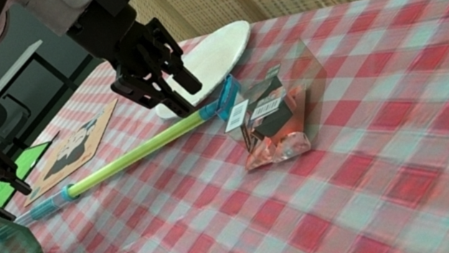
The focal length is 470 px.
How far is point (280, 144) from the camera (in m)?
0.452
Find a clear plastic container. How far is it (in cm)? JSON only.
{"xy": [305, 101], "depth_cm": 44.9}
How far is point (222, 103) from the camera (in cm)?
60.6
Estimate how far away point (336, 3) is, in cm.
104.8
